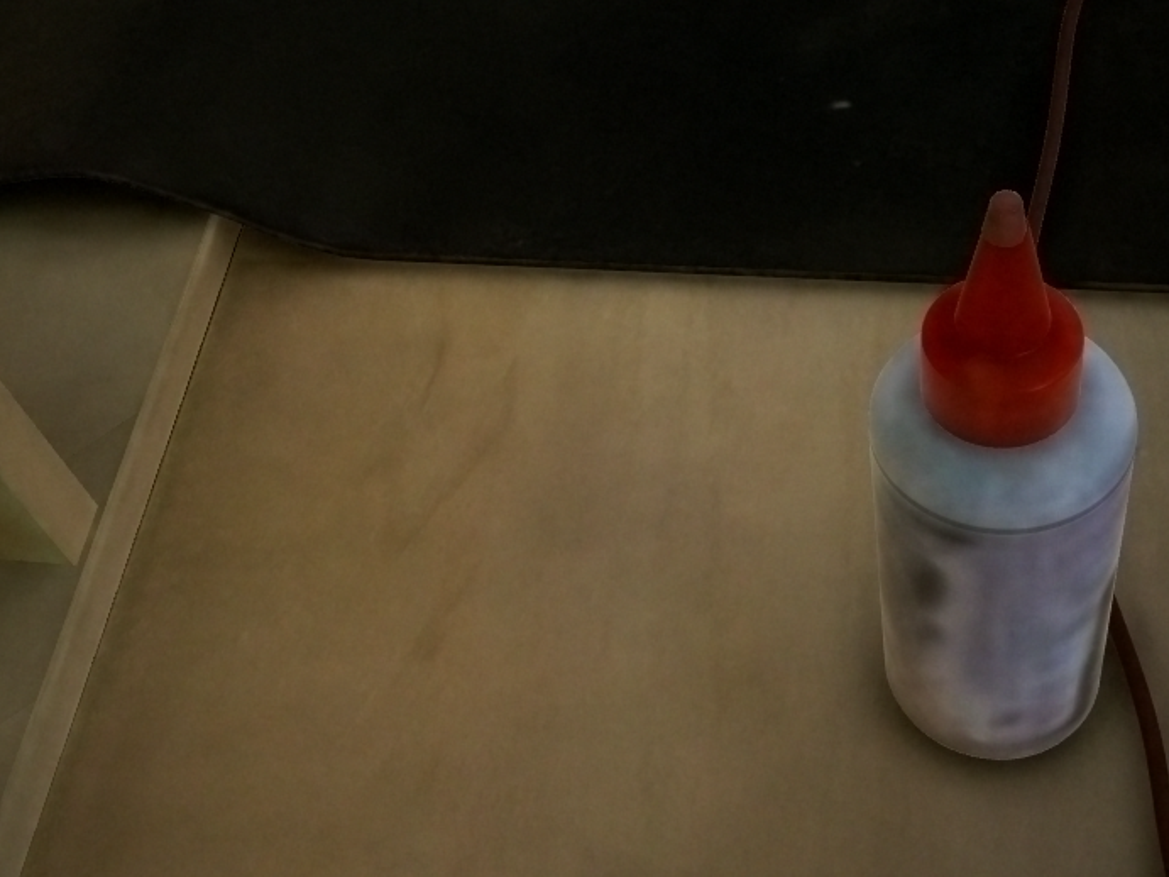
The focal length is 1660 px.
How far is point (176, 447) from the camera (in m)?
0.441
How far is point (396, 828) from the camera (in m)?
0.360
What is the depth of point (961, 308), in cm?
25.1
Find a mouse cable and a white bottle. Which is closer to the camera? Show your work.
Mouse cable: at (1049, 149), depth ≈ 41.6 cm
White bottle: at (1017, 600), depth ≈ 28.0 cm
Depths: 28.0 < 41.6
Closer to the camera: white bottle
